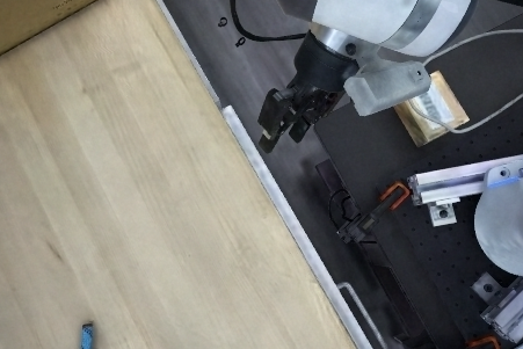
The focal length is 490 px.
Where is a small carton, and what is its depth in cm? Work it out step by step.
Position in the image: (434, 106)
Endpoints: (424, 113), (454, 94)
Size in pixels = sqrt((454 - 424)^2 + (113 - 94)^2) = 36 px
Real size ≈ 5.7 cm
Distance from the camera = focal length * real size / size in pixels = 490 * 5.7 / 36 = 77.6 cm
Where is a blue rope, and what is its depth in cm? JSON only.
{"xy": [88, 328], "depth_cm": 63.6}
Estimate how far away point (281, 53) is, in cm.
159.0
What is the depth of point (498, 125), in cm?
78.2
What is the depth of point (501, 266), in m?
0.694
